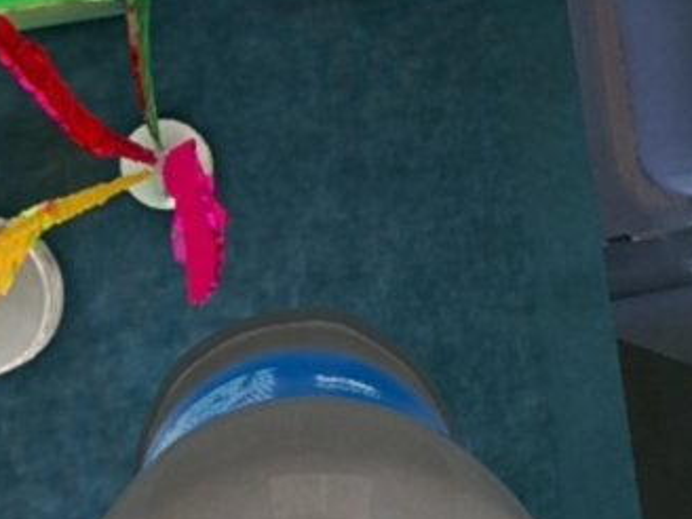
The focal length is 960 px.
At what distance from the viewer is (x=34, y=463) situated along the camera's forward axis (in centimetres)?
44.5

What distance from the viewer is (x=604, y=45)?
62.2cm

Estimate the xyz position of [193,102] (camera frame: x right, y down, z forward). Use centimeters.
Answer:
(-7.1, -7.3, 44.3)

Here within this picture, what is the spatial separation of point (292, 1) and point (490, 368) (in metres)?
0.193

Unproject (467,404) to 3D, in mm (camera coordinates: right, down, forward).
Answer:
(56, 67, 454)

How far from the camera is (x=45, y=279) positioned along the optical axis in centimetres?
41.8

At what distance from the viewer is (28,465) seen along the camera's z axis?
44.5 cm

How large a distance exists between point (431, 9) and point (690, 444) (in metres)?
0.270

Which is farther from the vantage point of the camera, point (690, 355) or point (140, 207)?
point (690, 355)

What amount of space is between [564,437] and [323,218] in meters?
0.151

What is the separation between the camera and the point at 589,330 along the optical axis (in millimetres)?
455

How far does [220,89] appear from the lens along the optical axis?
443 millimetres

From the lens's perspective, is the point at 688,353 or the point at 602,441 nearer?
the point at 602,441

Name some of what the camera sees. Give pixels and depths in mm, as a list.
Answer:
- colourful decoration (167, 176): 384 mm

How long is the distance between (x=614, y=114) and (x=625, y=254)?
0.640 ft

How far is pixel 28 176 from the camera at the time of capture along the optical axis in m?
0.441

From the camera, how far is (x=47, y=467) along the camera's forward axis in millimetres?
446
